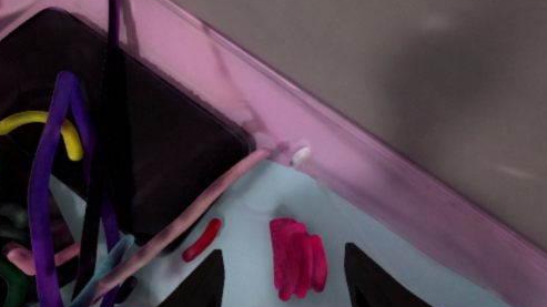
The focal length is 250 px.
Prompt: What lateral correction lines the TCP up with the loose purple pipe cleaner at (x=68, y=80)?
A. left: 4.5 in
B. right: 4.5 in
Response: A

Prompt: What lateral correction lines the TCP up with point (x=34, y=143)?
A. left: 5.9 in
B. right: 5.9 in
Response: A

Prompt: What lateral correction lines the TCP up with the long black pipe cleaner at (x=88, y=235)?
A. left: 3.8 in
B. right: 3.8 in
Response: A

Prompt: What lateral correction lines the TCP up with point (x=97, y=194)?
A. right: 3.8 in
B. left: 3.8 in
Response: B

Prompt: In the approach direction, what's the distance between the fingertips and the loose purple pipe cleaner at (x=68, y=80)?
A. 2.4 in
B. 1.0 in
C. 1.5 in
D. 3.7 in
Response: A

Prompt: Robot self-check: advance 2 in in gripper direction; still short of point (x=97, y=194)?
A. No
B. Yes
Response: A

